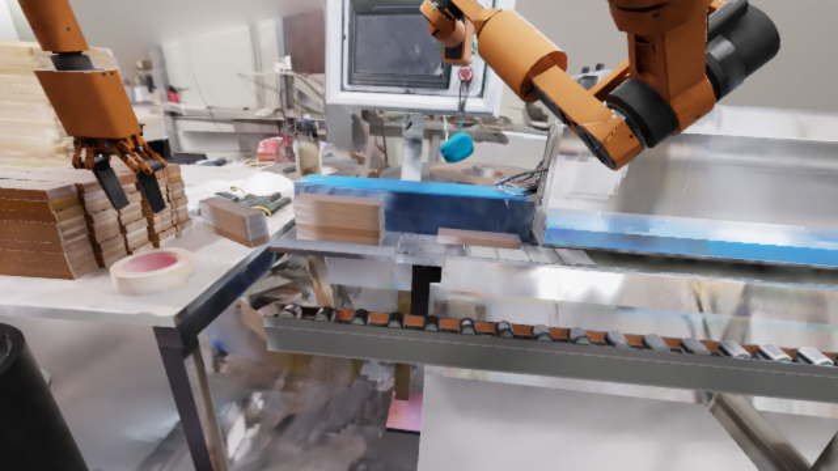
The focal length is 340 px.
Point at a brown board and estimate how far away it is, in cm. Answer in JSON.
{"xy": [60, 240], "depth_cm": 53.3}
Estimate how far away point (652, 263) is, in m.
0.678
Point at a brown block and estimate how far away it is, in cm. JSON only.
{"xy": [245, 212], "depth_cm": 70.3}
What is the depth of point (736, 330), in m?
0.652
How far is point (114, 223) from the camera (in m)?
0.608
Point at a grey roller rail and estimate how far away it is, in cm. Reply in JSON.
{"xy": [638, 355], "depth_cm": 44.0}
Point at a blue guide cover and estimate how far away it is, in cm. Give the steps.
Pixel: (419, 186)
Opposite edges: (299, 178), (503, 192)
Span in the image = sqrt((503 - 299)^2 + (192 - 178)^2) = 204 px
Physical span ≈ 47.6 cm
Depth = focal length * physical span / span in the image = 340 * 47.6 / 204 = 79.3 cm
